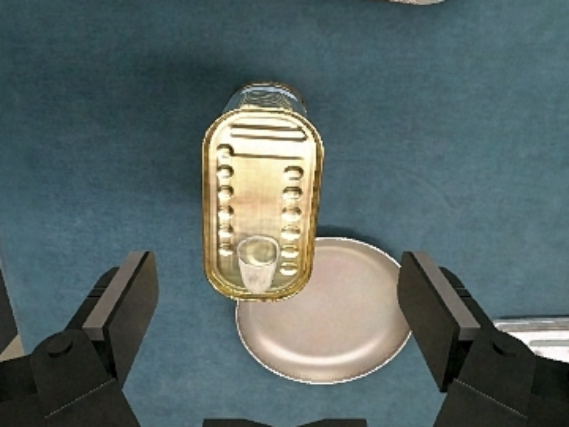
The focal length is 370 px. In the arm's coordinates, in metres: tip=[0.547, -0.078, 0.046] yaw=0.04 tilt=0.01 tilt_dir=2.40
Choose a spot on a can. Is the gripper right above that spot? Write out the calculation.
Can: at (263, 233)
Going straight down, the gripper lands at: (276, 212)
Offset right in the image ~ -0.006 m
Offset up in the image ~ -0.012 m
Image right, in the arm's axes = (cos(yaw), sin(yaw)) = (cos(0.04), sin(0.04)) = (0.999, 0.040)
Image up, in the arm's axes = (-sin(yaw), cos(yaw)) = (-0.040, 0.999)
Move = offset right * image right + offset up * image up = -0.006 * (0.999, 0.040) + (-0.012) * (-0.040, 0.999) = (-0.006, -0.012) m
Target = tip + move = (0.547, -0.078) + (-0.006, -0.012) = (0.541, -0.090) m
Length of the move = sqrt((-0.006)**2 + (-0.012)**2) = 0.013 m
Lined up (within 0.02 m)? 0.013 < 0.02, so yes
